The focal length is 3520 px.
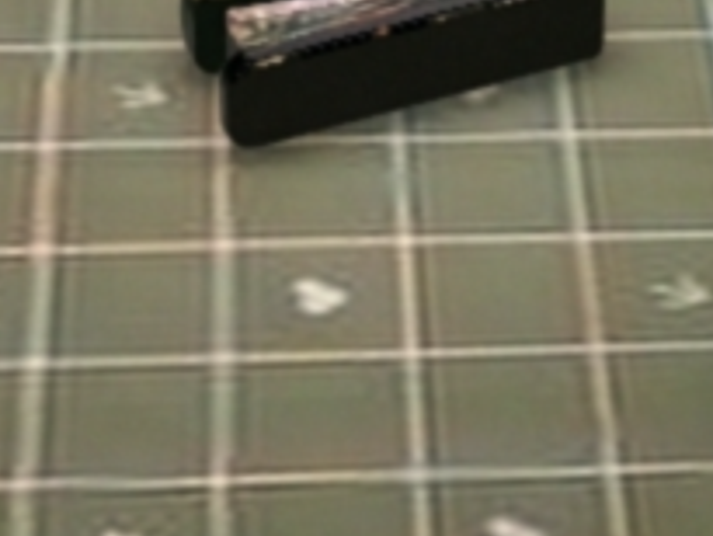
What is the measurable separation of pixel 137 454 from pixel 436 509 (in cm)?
7.9

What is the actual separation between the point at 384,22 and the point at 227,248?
0.084 meters

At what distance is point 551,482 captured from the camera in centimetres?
89.0

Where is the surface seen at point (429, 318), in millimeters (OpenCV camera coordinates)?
(20, 13, 942)

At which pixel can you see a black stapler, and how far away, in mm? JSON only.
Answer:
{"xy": [419, 5], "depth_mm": 1006}

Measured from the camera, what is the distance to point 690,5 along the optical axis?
3.473 ft

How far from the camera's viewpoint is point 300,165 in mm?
996

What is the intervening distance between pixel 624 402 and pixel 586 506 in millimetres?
42

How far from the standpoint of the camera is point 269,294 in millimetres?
951

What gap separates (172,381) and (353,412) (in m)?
0.049

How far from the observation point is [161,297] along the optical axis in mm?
950

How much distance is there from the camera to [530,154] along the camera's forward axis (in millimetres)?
999

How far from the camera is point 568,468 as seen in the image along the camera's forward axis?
89.4cm

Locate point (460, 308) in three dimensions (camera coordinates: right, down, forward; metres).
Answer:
(0.028, 0.011, 0.945)

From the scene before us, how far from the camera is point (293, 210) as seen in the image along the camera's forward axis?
980mm
